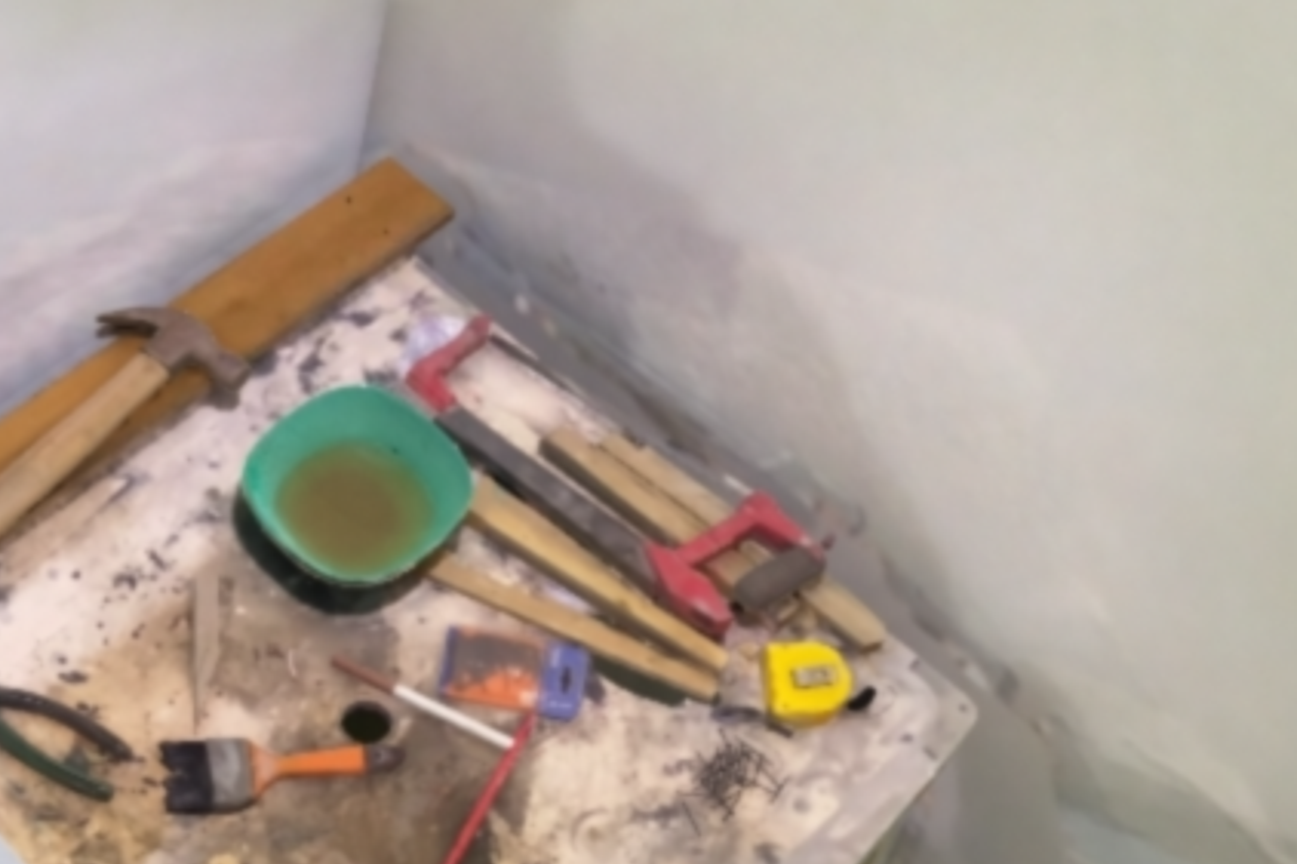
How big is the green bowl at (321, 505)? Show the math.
Physical size ≈ 16.2 cm
Edge pixels: (285, 415), (427, 556)
Size in pixels = √((427 − 285)² + (556 − 415)²) = 200 px
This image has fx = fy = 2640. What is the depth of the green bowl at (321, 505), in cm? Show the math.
Depth = focal length × physical size ÷ size in pixels = 2640 × 16.2 ÷ 200 = 213.8 cm
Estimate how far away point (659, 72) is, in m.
2.078
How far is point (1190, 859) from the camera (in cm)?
220.2
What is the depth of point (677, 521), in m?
2.178
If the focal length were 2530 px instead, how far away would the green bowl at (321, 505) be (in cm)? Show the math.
Depth = focal length × physical size ÷ size in pixels = 2530 × 16.2 ÷ 200 = 204.9 cm
